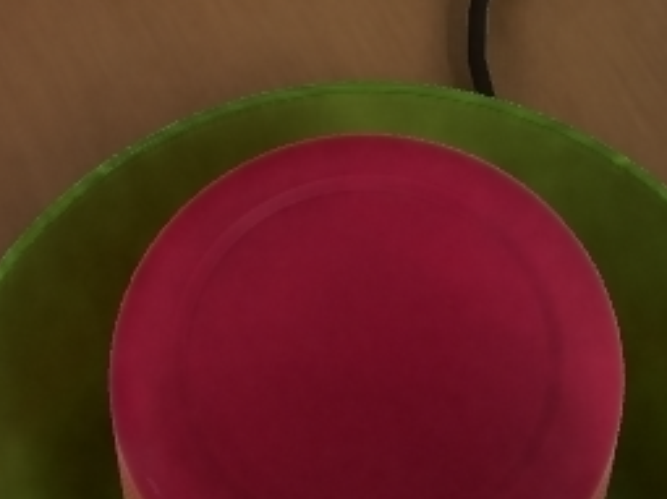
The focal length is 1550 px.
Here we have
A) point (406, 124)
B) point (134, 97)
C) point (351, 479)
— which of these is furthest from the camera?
point (134, 97)

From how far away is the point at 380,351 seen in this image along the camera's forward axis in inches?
6.60

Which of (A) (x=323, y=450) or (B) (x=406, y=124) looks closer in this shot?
(A) (x=323, y=450)

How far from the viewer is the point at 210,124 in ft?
0.718

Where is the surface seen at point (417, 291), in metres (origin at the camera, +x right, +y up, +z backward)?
(0.009, -0.005, -0.170)

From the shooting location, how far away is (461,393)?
0.544ft

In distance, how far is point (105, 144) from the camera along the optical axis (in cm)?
27.0

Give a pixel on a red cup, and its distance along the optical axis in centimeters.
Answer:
(401, 369), 16.7 centimeters

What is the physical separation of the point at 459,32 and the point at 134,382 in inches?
5.14

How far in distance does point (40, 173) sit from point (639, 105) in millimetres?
105

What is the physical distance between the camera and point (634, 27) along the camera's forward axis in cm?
27.8

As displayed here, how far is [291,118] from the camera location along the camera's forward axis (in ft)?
0.732

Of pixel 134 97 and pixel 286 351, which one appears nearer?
pixel 286 351

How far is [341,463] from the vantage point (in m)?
0.163

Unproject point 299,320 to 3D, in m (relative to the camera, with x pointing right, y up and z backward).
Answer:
(-0.004, -0.008, -0.169)

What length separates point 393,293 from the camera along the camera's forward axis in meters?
0.170

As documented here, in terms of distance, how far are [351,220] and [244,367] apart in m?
0.021
